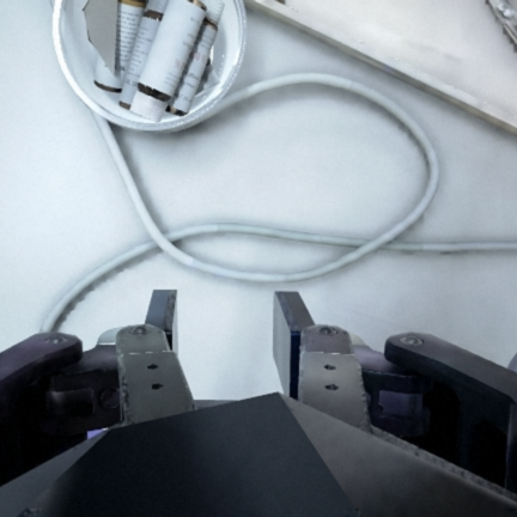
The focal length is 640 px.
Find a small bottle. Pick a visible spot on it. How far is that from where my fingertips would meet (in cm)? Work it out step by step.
Where the fingertips would meet: at (226, 321), depth ≈ 19.9 cm
Small bottle: at (166, 64), depth ≈ 39.5 cm
Forward = object depth − fingertip depth = 39.5 − 19.9 = 19.6 cm
Right of the fingertips ≈ -2.9 cm
Down from the fingertips ≈ -14.0 cm
Total distance = √(forward² + right² + down²) = √(19.6² + (-2.9)² + (-14.0)²) = 24.3 cm
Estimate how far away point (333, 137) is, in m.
0.47
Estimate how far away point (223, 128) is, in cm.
46.7
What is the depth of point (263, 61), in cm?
46.1
